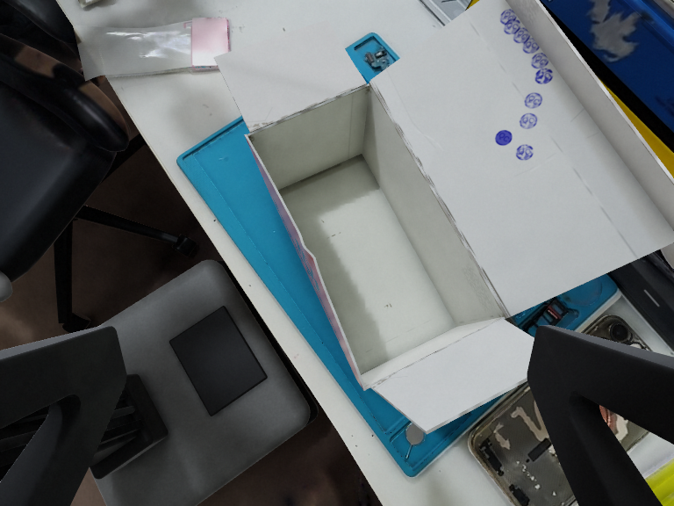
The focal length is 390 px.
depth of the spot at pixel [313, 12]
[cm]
39.4 centimetres

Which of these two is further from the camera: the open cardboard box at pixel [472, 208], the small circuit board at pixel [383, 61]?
the small circuit board

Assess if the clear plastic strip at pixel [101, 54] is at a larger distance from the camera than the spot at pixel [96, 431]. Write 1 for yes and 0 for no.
1

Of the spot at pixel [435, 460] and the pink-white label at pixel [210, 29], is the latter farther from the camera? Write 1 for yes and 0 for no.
1

